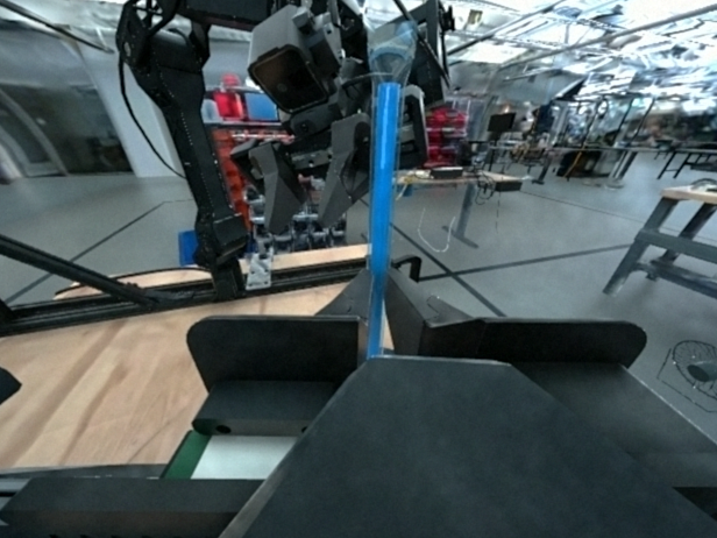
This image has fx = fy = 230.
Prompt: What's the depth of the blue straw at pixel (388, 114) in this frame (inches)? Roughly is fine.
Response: About 3 inches.

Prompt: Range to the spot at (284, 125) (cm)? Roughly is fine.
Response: The depth is 20 centimeters.

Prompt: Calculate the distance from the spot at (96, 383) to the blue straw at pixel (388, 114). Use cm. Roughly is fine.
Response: About 50 centimeters, straight-line.

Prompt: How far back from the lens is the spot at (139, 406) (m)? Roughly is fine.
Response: About 0.30 meters from the camera.

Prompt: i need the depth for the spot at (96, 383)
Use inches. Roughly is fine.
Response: It's 13 inches away.

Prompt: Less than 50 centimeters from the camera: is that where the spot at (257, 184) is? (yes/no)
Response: Yes.

